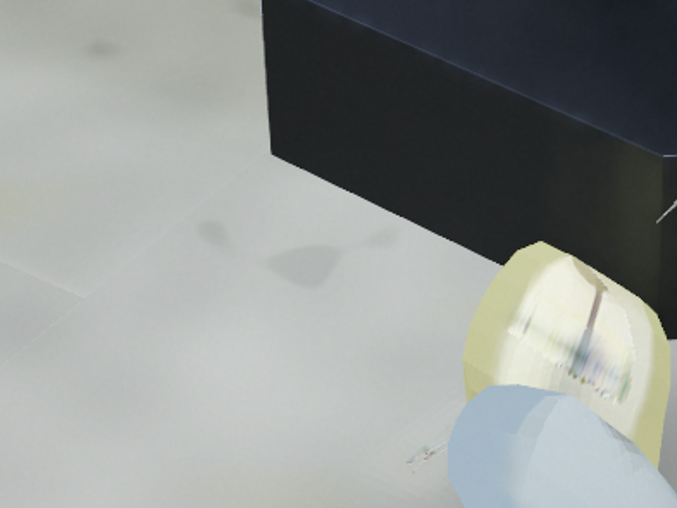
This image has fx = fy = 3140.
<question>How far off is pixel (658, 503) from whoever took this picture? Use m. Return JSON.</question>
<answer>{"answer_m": 2.50}</answer>
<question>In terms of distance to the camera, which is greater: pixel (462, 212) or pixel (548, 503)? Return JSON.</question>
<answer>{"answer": "pixel (462, 212)"}</answer>
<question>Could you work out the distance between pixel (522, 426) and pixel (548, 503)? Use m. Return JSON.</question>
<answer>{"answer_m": 0.06}</answer>
